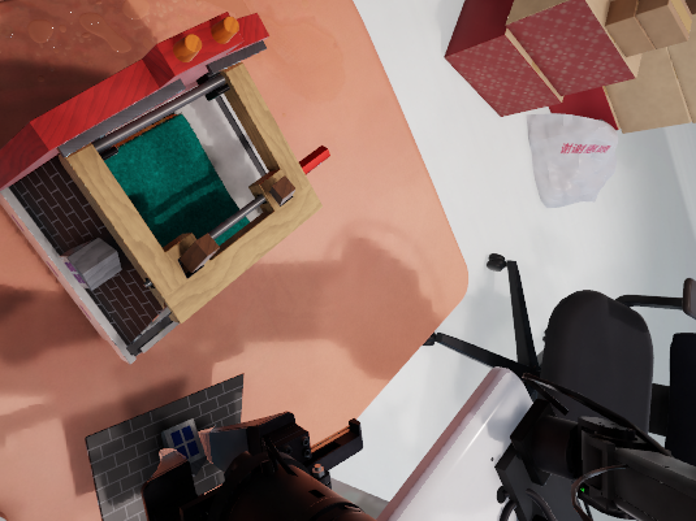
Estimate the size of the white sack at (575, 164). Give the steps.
Actual size ~ 34.9 cm
Endpoints: (570, 114), (579, 202)
Size in pixels = sqrt((579 - 570)**2 + (202 - 114)**2) = 88 px
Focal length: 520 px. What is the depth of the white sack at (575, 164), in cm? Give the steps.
Distance from the camera = focal length * actual size / size in pixels = 520 * 34.9 / 88 = 206.2 cm
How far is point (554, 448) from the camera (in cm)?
55.8
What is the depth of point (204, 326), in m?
0.431
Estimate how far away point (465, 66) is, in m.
1.740
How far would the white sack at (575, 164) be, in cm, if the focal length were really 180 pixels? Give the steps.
Distance from the camera = focal length * actual size / size in pixels = 180 * 34.9 / 88 = 71.4 cm
